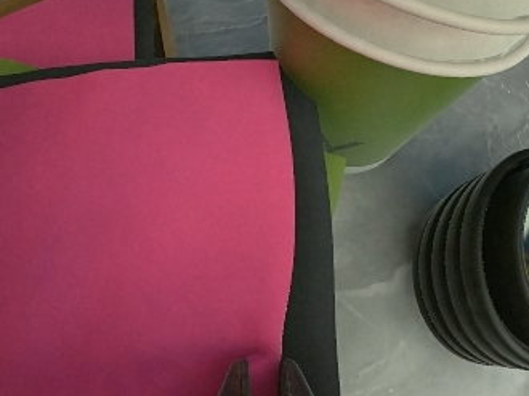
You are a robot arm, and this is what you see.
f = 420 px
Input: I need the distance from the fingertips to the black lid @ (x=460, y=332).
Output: 0.091 m
